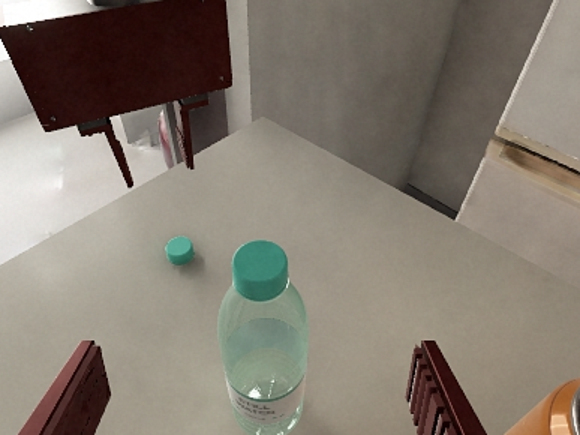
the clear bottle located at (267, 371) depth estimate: 0.272 m
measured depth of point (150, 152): 1.921 m
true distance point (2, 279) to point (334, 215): 0.416 m
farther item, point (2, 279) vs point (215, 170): point (215, 170)
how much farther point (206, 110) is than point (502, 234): 0.192 m
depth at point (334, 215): 0.573 m
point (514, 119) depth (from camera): 0.568 m
